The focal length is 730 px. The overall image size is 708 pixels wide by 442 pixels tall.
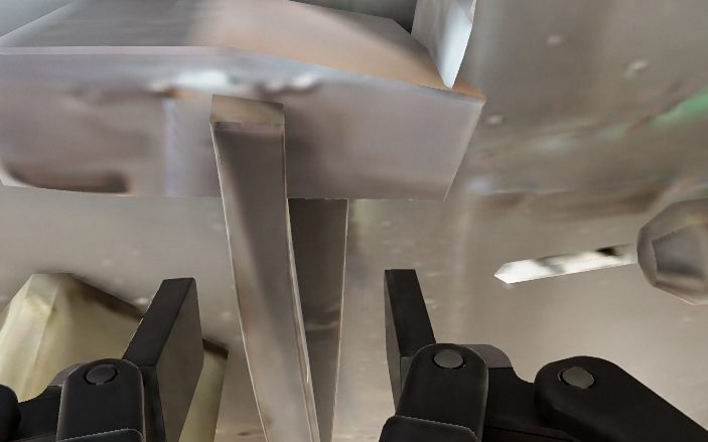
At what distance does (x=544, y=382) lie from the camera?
0.364 ft

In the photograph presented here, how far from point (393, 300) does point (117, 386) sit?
2.19 inches

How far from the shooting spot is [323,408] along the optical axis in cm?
26.2

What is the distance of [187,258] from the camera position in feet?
0.73

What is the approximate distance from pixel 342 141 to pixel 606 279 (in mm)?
125

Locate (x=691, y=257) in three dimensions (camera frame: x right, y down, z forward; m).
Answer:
(0.071, 0.008, 0.159)

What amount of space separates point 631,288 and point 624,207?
37 millimetres

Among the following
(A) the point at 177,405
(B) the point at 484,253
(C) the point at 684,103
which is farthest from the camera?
(B) the point at 484,253

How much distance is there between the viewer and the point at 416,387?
0.11 m

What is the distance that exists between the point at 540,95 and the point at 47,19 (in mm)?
116

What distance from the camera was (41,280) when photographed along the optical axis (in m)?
0.22

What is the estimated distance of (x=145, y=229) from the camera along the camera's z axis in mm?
213

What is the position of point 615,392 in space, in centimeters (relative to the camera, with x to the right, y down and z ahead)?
(3.7, 2.4, 10.8)

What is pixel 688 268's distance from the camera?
160mm

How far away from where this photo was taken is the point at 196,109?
0.14 meters

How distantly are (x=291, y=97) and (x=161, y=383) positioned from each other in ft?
0.19

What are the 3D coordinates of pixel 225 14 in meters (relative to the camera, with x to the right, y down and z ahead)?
(-0.026, -0.041, 0.144)

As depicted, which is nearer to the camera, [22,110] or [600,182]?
[22,110]

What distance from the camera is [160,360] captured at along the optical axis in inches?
5.05

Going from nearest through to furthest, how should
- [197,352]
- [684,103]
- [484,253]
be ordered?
1. [197,352]
2. [684,103]
3. [484,253]

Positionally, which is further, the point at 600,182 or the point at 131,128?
the point at 600,182

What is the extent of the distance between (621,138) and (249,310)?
4.20 inches

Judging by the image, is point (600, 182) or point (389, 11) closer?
point (389, 11)
